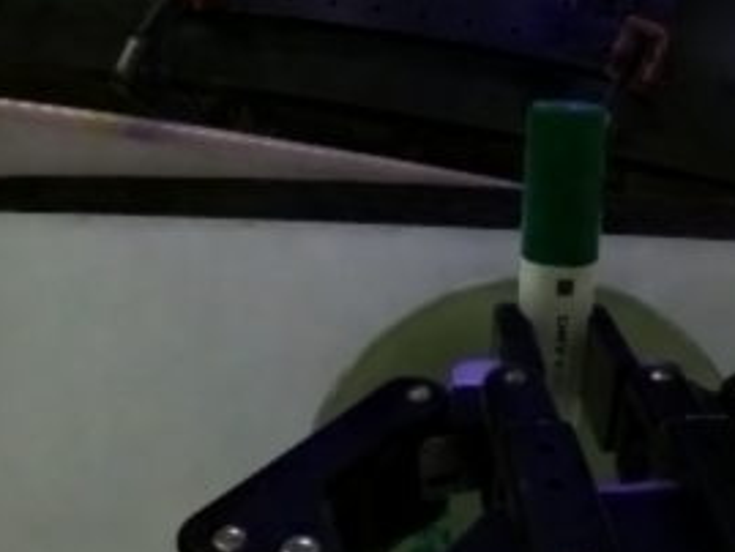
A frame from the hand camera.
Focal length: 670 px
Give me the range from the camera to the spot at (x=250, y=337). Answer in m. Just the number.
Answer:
0.292
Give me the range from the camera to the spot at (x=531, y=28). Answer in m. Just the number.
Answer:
0.338
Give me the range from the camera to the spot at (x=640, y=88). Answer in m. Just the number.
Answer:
0.325
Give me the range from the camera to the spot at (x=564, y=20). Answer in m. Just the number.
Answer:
0.337
